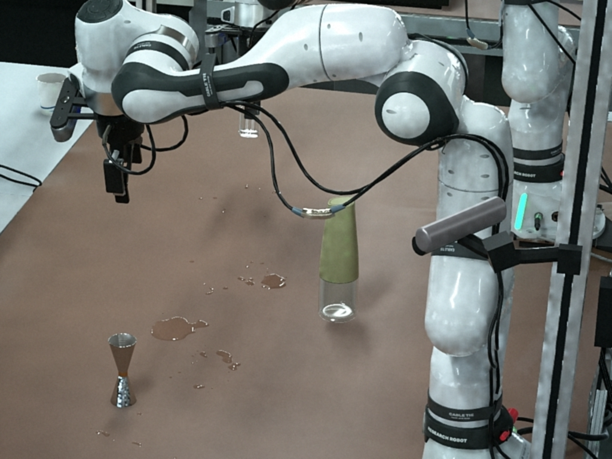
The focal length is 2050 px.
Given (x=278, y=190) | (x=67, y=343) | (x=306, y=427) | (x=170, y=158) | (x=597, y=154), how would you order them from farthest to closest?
(x=170, y=158) > (x=67, y=343) > (x=306, y=427) > (x=278, y=190) > (x=597, y=154)

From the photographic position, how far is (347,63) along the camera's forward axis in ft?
9.522

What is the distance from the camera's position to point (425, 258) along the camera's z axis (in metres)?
4.011

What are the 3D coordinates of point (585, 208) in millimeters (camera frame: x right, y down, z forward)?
(308, -23, 2261)

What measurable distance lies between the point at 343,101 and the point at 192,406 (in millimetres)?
1470

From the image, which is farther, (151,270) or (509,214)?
(151,270)

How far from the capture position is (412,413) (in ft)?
11.339

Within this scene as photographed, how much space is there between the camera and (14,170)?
4280mm

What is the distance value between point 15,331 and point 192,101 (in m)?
0.913

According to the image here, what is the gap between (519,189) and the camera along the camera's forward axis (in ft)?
13.279

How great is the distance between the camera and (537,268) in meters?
3.982

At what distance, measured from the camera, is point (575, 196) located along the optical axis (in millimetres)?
2259

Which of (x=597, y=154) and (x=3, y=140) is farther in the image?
(x=3, y=140)

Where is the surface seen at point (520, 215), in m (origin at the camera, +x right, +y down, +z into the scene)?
(0.425, -0.028, 4.055)

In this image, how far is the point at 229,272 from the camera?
3.933 metres

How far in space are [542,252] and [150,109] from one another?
84.4 cm

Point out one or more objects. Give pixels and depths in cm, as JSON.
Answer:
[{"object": "silver metal jigger", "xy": [124, 344], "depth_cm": 344.9}, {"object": "green bottle", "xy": [343, 241], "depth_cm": 369.0}]

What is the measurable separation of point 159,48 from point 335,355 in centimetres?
86.9
